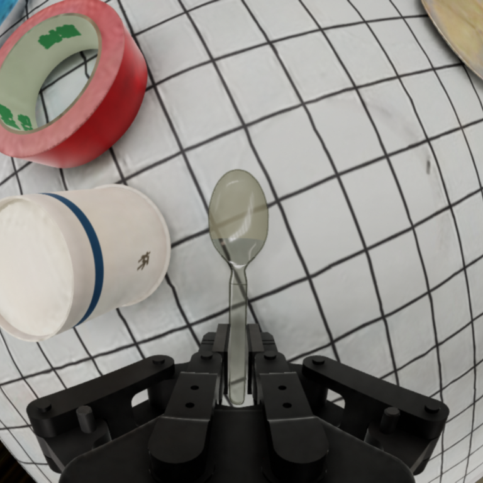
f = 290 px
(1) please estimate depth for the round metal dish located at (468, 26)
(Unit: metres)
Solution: 0.137 metres
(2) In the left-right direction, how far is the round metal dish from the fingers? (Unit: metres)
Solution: right 0.201 metres
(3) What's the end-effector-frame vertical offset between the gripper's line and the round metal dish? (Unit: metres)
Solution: up 0.238 metres
